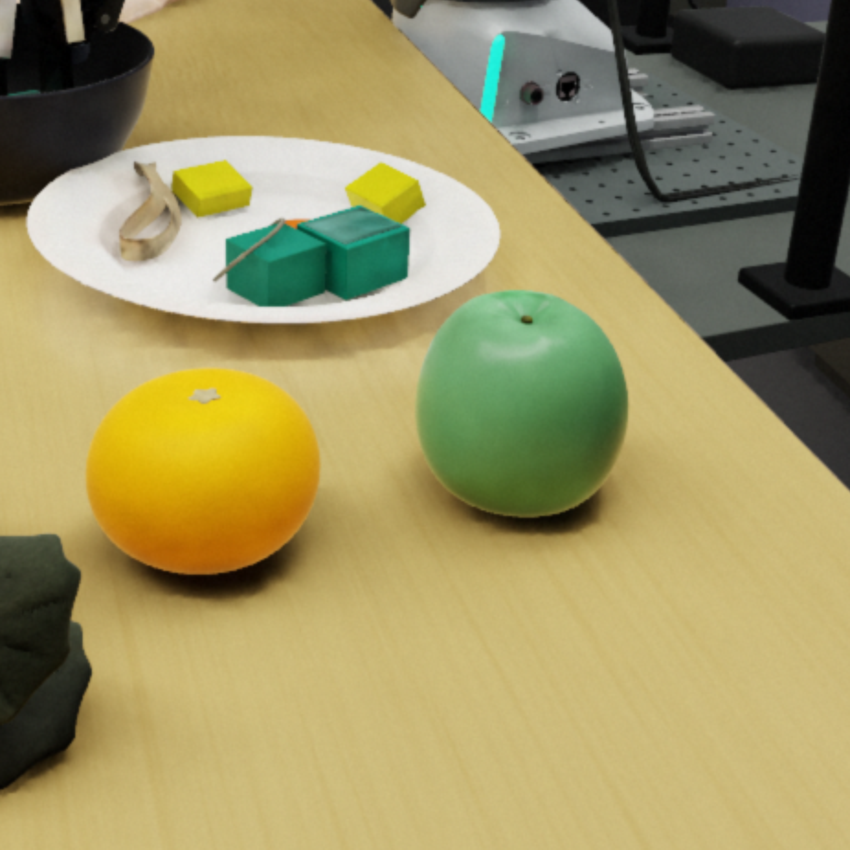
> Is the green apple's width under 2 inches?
No
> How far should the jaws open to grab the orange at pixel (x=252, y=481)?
About 3.0 inches
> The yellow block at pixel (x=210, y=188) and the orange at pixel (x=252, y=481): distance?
About 12.8 inches
